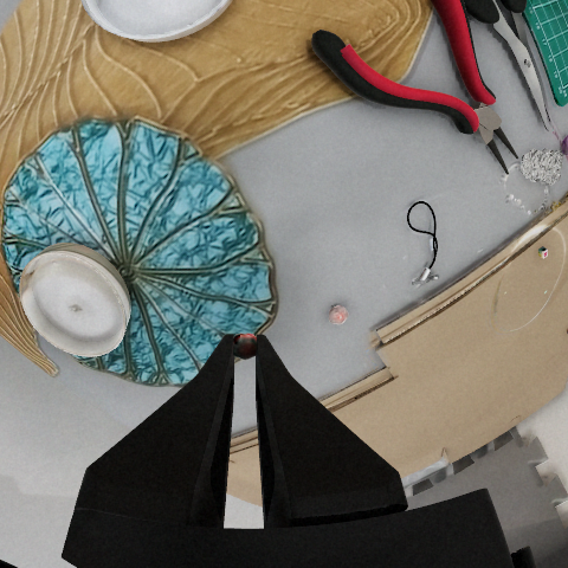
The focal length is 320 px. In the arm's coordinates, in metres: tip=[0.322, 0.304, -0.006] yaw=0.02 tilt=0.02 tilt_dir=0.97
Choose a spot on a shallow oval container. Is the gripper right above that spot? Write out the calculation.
Shallow oval container: at (95, 310)
Spot straight below the gripper: (245, 276)
Error right in the image: about -0.086 m
Error up in the image: about -0.021 m
Image right, in the arm's axes = (cos(yaw), sin(yaw)) = (cos(0.02), sin(0.02)) = (1.000, 0.020)
Image up, in the arm's axes = (-sin(yaw), cos(yaw)) = (-0.020, 1.000)
Move = error right * image right + error up * image up = -0.086 * (1.000, 0.020) + (-0.021) * (-0.020, 1.000) = (-0.086, -0.023) m
New position = tip + move = (0.322, 0.304) + (-0.086, -0.023) = (0.236, 0.281) m
Distance to move = sqrt((-0.086)^2 + (-0.023)^2) = 0.089 m
Lined up (within 0.02 m)? 0.089 >= 0.02, so no
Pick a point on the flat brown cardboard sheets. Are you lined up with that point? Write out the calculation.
Flat brown cardboard sheets: at (427, 402)
Spot straight below the gripper: (245, 276)
Error right in the image: about 0.145 m
Error up in the image: about -0.111 m
Image right, in the arm's axes = (cos(yaw), sin(yaw)) = (cos(0.02), sin(0.02)) = (1.000, 0.020)
Image up, in the arm's axes = (-sin(yaw), cos(yaw)) = (-0.020, 1.000)
Move = error right * image right + error up * image up = 0.145 * (1.000, 0.020) + (-0.111) * (-0.020, 1.000) = (0.147, -0.108) m
New position = tip + move = (0.322, 0.304) + (0.147, -0.108) = (0.469, 0.196) m
Distance to move = sqrt(0.147^2 + (-0.108)^2) = 0.182 m
Lined up (within 0.02 m)? 0.182 >= 0.02, so no
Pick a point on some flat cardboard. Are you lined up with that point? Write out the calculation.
Flat cardboard: at (387, 333)
Spot straight below the gripper: (245, 276)
Error right in the image: about 0.086 m
Error up in the image: about -0.038 m
Image right, in the arm's axes = (cos(yaw), sin(yaw)) = (cos(0.02), sin(0.02)) = (1.000, 0.020)
Image up, in the arm's axes = (-sin(yaw), cos(yaw)) = (-0.020, 1.000)
Move = error right * image right + error up * image up = 0.086 * (1.000, 0.020) + (-0.038) * (-0.020, 1.000) = (0.087, -0.036) m
New position = tip + move = (0.322, 0.304) + (0.087, -0.036) = (0.409, 0.268) m
Distance to move = sqrt(0.087^2 + (-0.036)^2) = 0.094 m
Lined up (within 0.02 m)? 0.094 >= 0.02, so no
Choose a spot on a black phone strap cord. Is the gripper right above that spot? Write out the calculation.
Black phone strap cord: at (419, 281)
Spot straight below the gripper: (245, 276)
Error right in the image: about 0.097 m
Error up in the image: about -0.001 m
Image right, in the arm's axes = (cos(yaw), sin(yaw)) = (cos(0.02), sin(0.02)) = (1.000, 0.020)
Image up, in the arm's axes = (-sin(yaw), cos(yaw)) = (-0.020, 1.000)
Move = error right * image right + error up * image up = 0.097 * (1.000, 0.020) + (-0.001) * (-0.020, 1.000) = (0.097, 0.001) m
New position = tip + move = (0.322, 0.304) + (0.097, 0.001) = (0.419, 0.305) m
Distance to move = sqrt(0.097^2 + 0.001^2) = 0.097 m
Lined up (within 0.02 m)? 0.097 >= 0.02, so no
